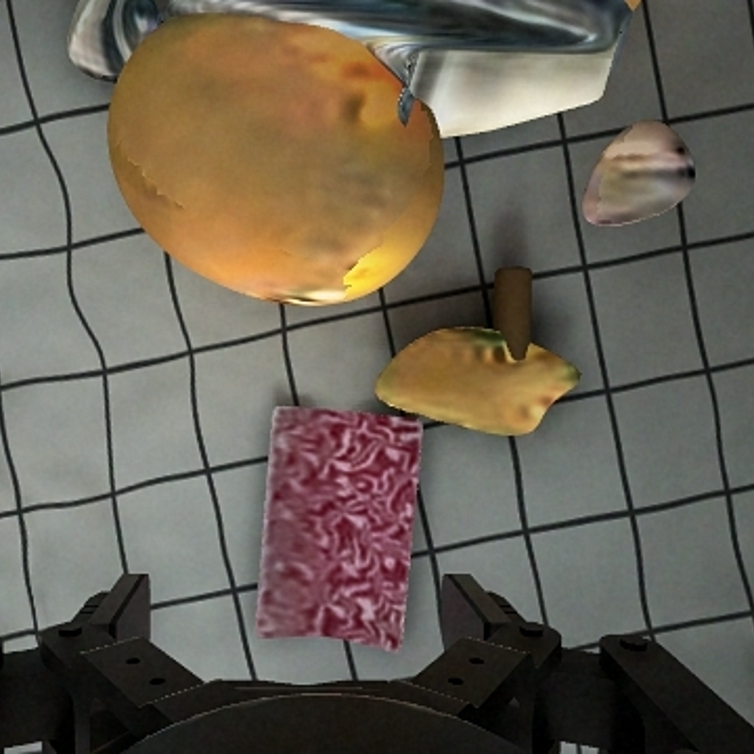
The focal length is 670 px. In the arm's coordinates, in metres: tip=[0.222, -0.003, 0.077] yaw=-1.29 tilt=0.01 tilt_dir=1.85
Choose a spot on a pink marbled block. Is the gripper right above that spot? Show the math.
Pink marbled block: pixel (357, 597)
Where the gripper would land: (293, 542)
Offset right in the picture: about 0.024 m
Offset up in the picture: about -0.021 m
Picture right, in the arm's axes = (cos(yaw), sin(yaw)) = (cos(-1.29), sin(-1.29)) = (0.277, -0.961)
Picture up, in the arm's axes = (-sin(yaw), cos(yaw)) = (0.961, 0.277)
Move = offset right * picture right + offset up * picture up = 0.024 * (0.277, -0.961) + (-0.021) * (0.961, 0.277) = (-0.014, -0.029) m
Target = tip + move = (0.222, -0.003) + (-0.014, -0.029) = (0.208, -0.032) m
Distance to move = sqrt((-0.014)^2 + (-0.029)^2) = 0.032 m
Lined up (within 0.02 m)? 0.032 >= 0.02, so no
